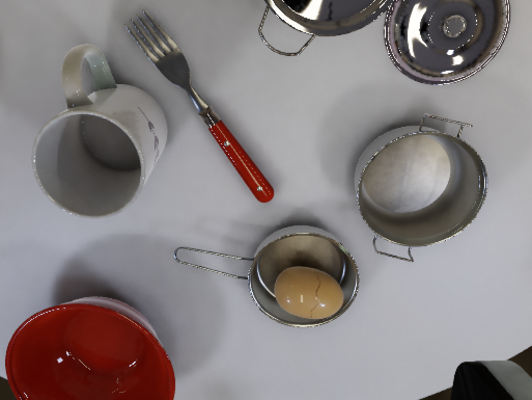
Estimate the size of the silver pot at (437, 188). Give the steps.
Actual size: about 10.0 cm
Edges: (362, 216), (480, 156)
Apparent size = sqrt((480 - 362)^2 + (216 - 156)^2) = 132 px
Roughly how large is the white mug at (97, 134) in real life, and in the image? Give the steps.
Actual size: about 8.8 cm
Edges: (52, 118), (159, 157)
Apparent size = sqrt((159 - 52)^2 + (157 - 118)^2) = 114 px
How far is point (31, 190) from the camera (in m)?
0.446
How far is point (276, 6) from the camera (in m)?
0.310
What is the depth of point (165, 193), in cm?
43.5
